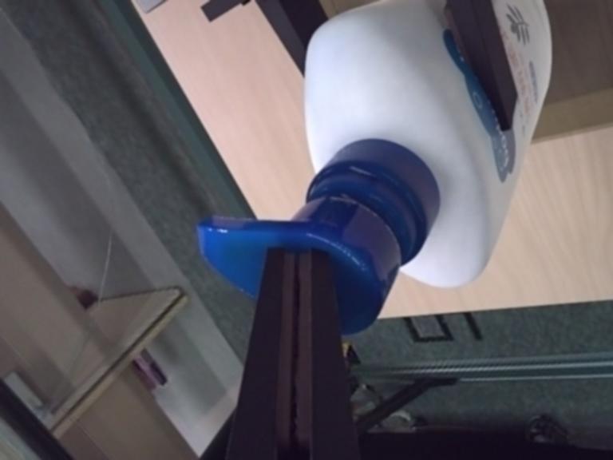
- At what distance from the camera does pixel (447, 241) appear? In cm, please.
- Roughly 15.7 cm.
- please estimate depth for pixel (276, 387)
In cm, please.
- Roughly 8.3 cm from the viewpoint.
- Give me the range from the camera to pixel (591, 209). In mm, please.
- I'd estimate 414 mm.
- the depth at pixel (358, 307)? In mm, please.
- Somewhere near 117 mm.
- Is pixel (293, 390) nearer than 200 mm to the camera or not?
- yep
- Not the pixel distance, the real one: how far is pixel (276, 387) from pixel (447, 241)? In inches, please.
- I'd say 3.6 in.
